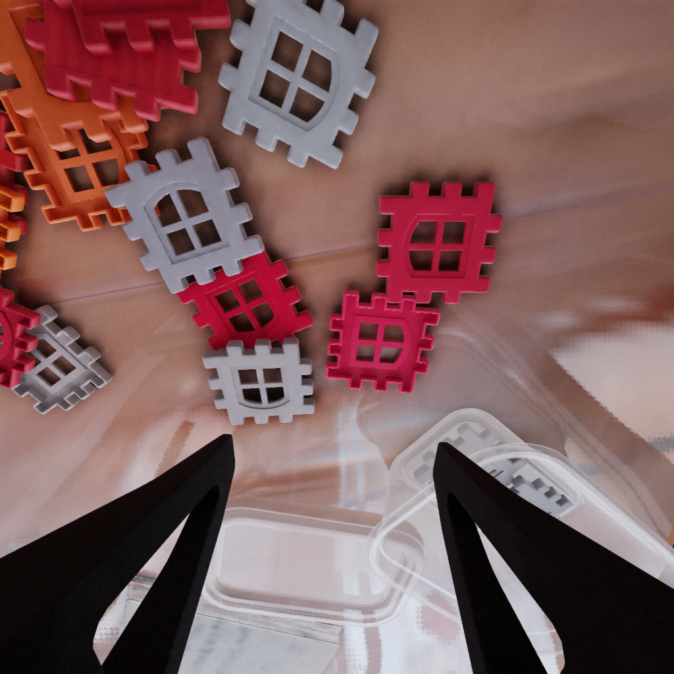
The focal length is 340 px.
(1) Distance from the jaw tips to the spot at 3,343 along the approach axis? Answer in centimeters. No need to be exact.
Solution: 7 centimeters or so.
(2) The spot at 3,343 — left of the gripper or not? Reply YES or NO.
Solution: YES
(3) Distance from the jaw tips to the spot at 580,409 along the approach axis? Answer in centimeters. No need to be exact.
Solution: That'd be 8 centimeters.
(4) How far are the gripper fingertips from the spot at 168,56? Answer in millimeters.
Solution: Looks like 150 millimeters.
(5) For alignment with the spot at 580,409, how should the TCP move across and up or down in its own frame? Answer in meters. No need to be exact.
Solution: Move 0.14 meters to the right and 0.04 meters down.
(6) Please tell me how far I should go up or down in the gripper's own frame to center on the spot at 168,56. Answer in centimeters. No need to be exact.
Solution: The gripper should go 12 centimeters up.
